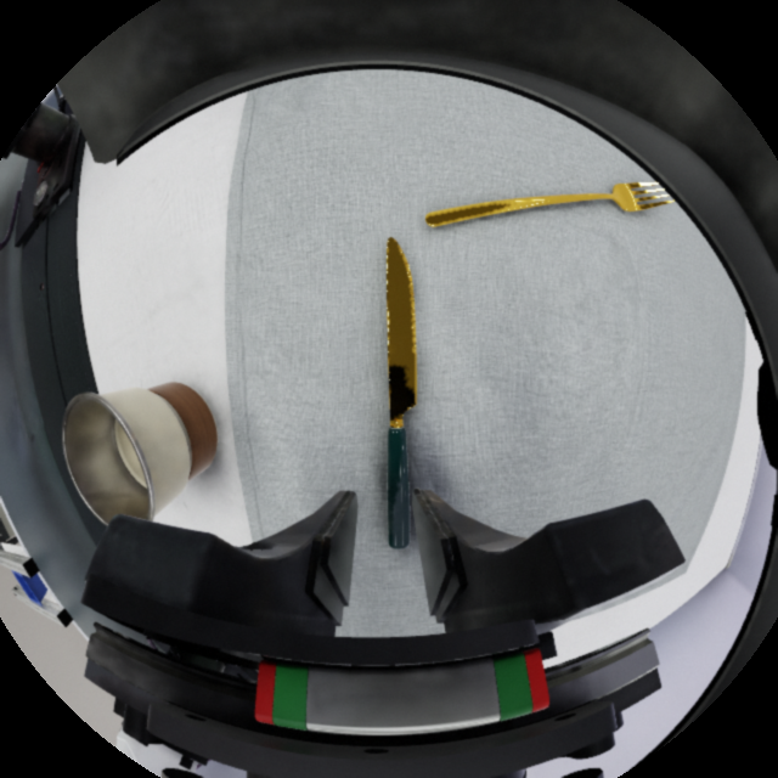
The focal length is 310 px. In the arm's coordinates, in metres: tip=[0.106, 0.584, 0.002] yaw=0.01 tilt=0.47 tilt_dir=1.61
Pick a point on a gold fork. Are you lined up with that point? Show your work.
Gold fork: at (625, 192)
Going straight down, the gripper lands at: (385, 451)
Error right in the image ≈ 0.186 m
Error up in the image ≈ 0.184 m
Image right, in the arm's axes = (cos(yaw), sin(yaw)) = (cos(0.01), sin(0.01)) = (1.000, 0.010)
Image up, in the arm's axes = (-sin(yaw), cos(yaw)) = (-0.010, 1.000)
Move = error right × image right + error up × image up = 0.186 × (1.000, 0.010) + 0.184 × (-0.010, 1.000) = (0.184, 0.186) m
Goal = tip + move = (0.106, 0.584) + (0.184, 0.186) = (0.290, 0.770) m
Distance to move = √(0.184² + 0.186²) = 0.262 m
Lined up (within 0.02 m)? 0.262 ≥ 0.02, so no
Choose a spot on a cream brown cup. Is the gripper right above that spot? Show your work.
Cream brown cup: at (120, 443)
Going straight down, the gripper lands at: (385, 451)
Error right in the image ≈ -0.174 m
Error up in the image ≈ 0.014 m
Image right, in the arm's axes = (cos(yaw), sin(yaw)) = (cos(0.01), sin(0.01)) = (1.000, 0.010)
Image up, in the arm's axes = (-sin(yaw), cos(yaw)) = (-0.010, 1.000)
Move = error right × image right + error up × image up = -0.174 × (1.000, 0.010) + 0.014 × (-0.010, 1.000) = (-0.174, 0.012) m
Goal = tip + move = (0.106, 0.584) + (-0.174, 0.012) = (-0.068, 0.596) m
Distance to move = √((-0.174)² + 0.012²) = 0.174 m
Lined up (within 0.02 m)? 0.174 ≥ 0.02, so no
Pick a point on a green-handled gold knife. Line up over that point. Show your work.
Green-handled gold knife: at (404, 320)
Going straight down, the gripper lands at: (385, 451)
Error right in the image ≈ 0.013 m
Error up in the image ≈ 0.078 m
Image right, in the arm's axes = (cos(yaw), sin(yaw)) = (cos(0.01), sin(0.01)) = (1.000, 0.010)
Image up, in the arm's axes = (-sin(yaw), cos(yaw)) = (-0.010, 1.000)
Move = error right × image right + error up × image up = 0.013 × (1.000, 0.010) + 0.078 × (-0.010, 1.000) = (0.012, 0.078) m
Goal = tip + move = (0.106, 0.584) + (0.012, 0.078) = (0.118, 0.662) m
Distance to move = √(0.012² + 0.078²) = 0.079 m
Lined up before moving (within 0.02 m)? 0.079 ≥ 0.02, so no
